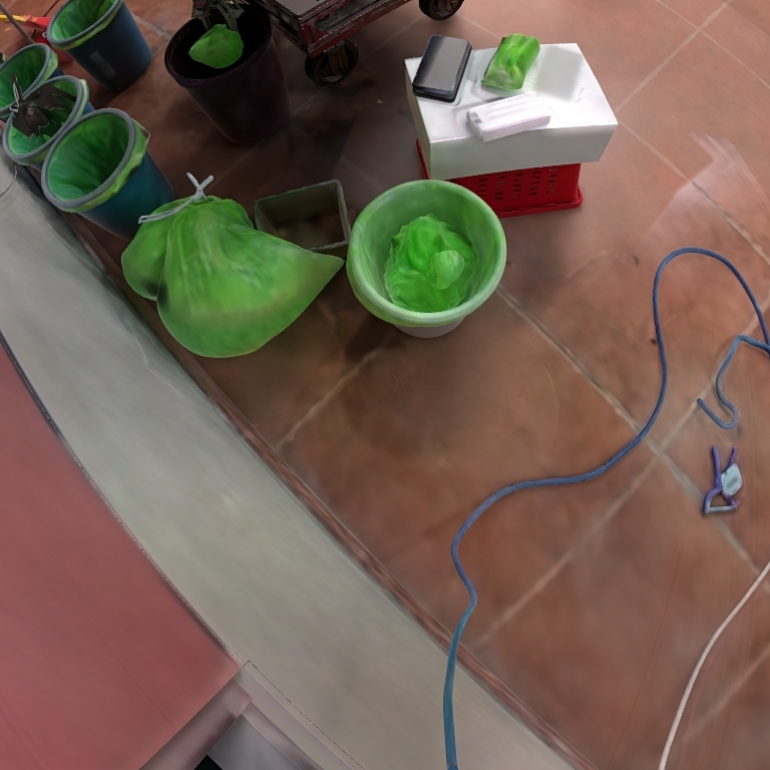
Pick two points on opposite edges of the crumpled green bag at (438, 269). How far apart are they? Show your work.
Physical span ≈ 16.1 cm
Endpoints: (390, 249), (469, 283)
Apparent span = √((469 − 390)² + (283 − 249)²) = 86 px
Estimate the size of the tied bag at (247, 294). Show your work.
Physical span ≈ 28.4 cm
Endpoints: (166, 251), (294, 320)
Apparent span = √((294 − 166)² + (320 − 251)²) = 145 px
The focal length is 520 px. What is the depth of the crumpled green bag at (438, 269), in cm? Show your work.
Distance from the camera = focal length × physical span ÷ apparent span = 520 × 16.1 ÷ 86 = 97.3 cm
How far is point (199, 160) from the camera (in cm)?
126.4
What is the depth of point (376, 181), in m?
1.174
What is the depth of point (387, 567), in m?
1.045
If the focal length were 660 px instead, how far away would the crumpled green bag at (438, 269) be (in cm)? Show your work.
Distance from the camera = focal length × physical span ÷ apparent span = 660 × 16.1 ÷ 86 = 123.6 cm
